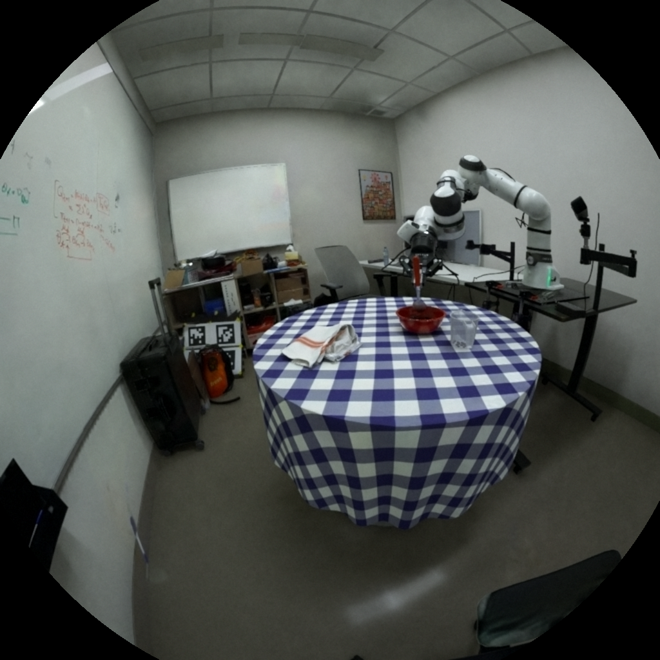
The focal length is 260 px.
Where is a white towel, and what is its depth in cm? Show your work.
Position in the image: (322, 341)
Opposite edges: (296, 363), (352, 326)
Apparent span = sqrt((352 - 296)**2 + (363 - 326)**2) = 67 px
Physical span ~ 18.2 cm
Distance from the camera = focal length * physical span / apparent span = 260 * 18.2 / 67 = 70.6 cm
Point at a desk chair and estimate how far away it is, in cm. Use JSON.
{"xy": [340, 260], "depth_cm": 238.5}
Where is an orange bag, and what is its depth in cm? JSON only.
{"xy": [218, 367], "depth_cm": 172.2}
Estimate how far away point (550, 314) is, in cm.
62.5
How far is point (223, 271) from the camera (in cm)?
207.9
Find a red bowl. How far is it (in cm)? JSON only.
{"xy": [438, 320], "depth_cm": 71.2}
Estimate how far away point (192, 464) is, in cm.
115.2
